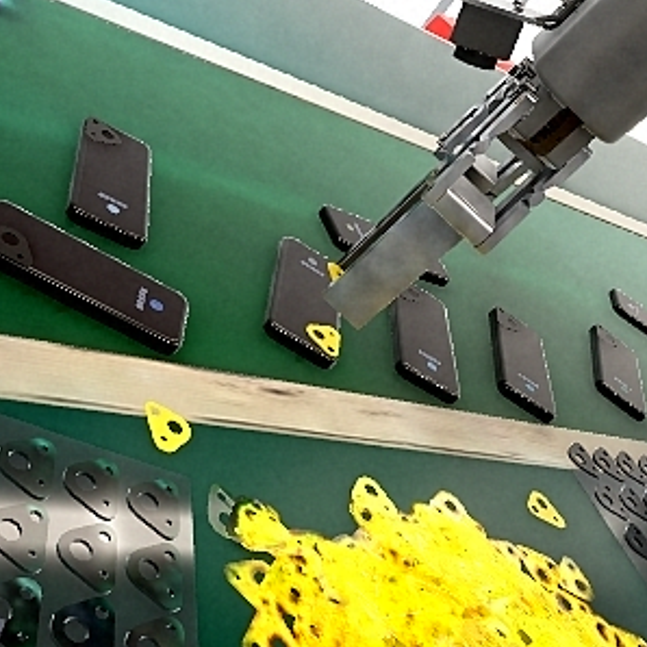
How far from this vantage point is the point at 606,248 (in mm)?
1106

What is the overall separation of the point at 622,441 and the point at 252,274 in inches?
12.46

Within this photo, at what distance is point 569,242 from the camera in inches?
40.87

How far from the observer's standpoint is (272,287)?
57.6cm

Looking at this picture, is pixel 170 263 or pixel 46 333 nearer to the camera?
pixel 46 333

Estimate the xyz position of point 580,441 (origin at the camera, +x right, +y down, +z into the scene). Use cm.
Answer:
(17.7, 8.0, 68.1)

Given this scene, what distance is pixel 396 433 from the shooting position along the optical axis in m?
0.546

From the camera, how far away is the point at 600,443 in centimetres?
69.7

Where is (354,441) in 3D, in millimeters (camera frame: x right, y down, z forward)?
(16, 62, 516)

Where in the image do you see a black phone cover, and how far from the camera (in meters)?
[428, 326], 0.656 meters

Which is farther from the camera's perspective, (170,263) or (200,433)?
(170,263)

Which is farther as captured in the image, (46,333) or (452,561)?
(452,561)

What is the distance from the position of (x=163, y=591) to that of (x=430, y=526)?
6.98 inches

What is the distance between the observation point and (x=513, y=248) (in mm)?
912

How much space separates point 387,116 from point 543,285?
0.244m

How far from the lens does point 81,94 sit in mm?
621

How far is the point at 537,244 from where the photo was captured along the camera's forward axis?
0.965 meters

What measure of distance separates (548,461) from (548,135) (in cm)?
32.6
